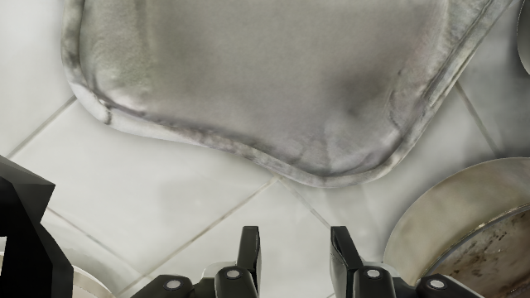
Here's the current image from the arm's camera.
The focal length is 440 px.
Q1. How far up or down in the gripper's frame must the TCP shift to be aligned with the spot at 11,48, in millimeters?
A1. The gripper's vertical error to the spot at 11,48, expressed in its own frame, is 81 millimeters up.

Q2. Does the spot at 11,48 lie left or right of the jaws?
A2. Left for the spot at 11,48.

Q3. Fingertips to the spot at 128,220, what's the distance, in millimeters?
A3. The fingertips are 122 millimeters from the spot at 128,220.

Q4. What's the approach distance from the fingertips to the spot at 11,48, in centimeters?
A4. About 4.0 centimeters, forward only.

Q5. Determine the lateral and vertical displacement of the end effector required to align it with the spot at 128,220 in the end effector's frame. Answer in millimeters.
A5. The sideways and vertical offset from the gripper's axis to the spot at 128,220 is 94 millimeters to the left and 20 millimeters down.

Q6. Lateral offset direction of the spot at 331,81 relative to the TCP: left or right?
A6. I'd say right.

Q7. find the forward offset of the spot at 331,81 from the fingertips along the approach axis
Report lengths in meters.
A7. About 0.059 meters, forward only.

